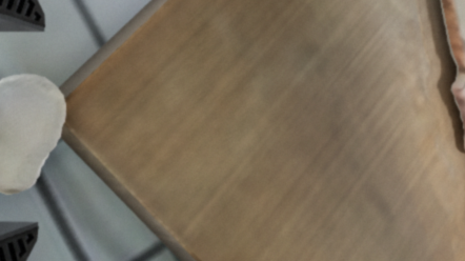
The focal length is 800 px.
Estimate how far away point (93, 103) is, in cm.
23.2
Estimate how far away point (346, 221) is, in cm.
28.1
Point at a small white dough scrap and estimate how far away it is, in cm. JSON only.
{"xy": [19, 145], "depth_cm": 22.0}
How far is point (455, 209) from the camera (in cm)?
31.2
